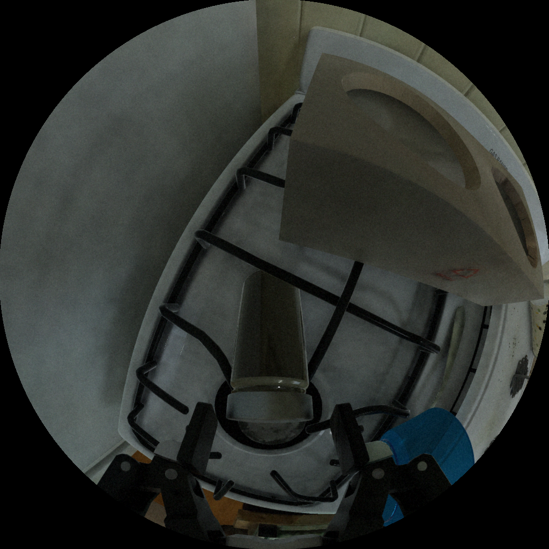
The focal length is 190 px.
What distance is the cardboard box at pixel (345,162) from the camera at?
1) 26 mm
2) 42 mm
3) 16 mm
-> 2)
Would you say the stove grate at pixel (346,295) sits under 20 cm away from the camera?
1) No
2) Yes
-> 2)
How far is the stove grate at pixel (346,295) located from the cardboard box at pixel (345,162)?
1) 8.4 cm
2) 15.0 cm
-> 1)
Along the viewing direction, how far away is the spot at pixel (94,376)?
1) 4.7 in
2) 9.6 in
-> 1)
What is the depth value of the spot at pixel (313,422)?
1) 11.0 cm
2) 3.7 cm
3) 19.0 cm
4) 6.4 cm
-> 3)
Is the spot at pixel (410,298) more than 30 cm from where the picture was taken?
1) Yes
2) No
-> 2)
